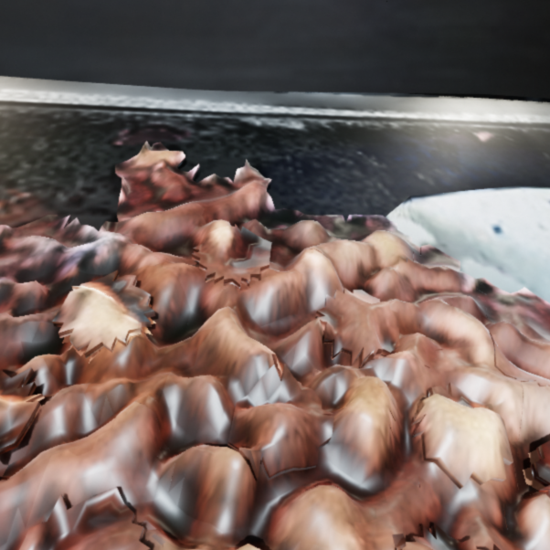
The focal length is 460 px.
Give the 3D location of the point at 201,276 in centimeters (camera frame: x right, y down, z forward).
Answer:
(-2.0, 0.0, 12.8)

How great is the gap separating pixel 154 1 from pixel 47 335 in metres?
0.145

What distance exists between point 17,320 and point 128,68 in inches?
5.41

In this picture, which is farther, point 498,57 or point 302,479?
point 498,57

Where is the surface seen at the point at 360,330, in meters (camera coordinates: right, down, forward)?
(0.022, 0.014, 0.116)

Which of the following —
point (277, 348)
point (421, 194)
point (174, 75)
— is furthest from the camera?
point (174, 75)

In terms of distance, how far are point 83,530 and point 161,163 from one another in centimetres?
12.4

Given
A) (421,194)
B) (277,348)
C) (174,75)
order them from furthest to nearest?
(174,75)
(421,194)
(277,348)

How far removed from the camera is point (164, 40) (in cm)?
19.9

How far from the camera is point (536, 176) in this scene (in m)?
0.202

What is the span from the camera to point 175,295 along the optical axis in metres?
0.125

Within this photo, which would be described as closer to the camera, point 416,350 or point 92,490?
point 92,490

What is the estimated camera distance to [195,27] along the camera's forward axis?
0.643ft

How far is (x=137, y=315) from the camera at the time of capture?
0.377 feet

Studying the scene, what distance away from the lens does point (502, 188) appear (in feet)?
0.607

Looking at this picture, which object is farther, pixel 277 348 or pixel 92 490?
pixel 277 348

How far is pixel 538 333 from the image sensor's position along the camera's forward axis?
0.138 m

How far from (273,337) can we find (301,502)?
0.042 metres

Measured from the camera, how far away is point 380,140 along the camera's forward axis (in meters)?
0.207

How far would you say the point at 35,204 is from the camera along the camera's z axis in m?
0.157

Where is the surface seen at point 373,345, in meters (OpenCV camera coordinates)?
(0.024, 0.017, 0.112)

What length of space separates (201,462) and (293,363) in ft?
0.104

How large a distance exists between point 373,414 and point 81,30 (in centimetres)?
19.4
